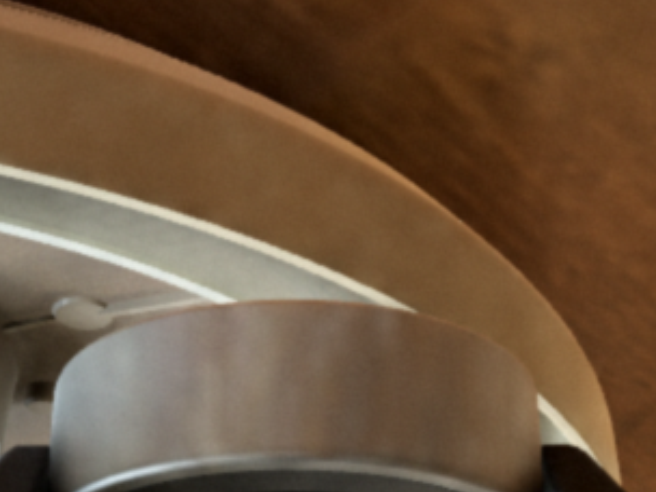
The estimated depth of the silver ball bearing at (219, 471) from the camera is 8.6 centimetres.
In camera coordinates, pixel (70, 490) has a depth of 9.1 centimetres.
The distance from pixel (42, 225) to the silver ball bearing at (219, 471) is 5.8 centimetres.
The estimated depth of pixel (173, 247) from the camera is 14.6 centimetres.
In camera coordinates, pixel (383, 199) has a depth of 13.9 centimetres.
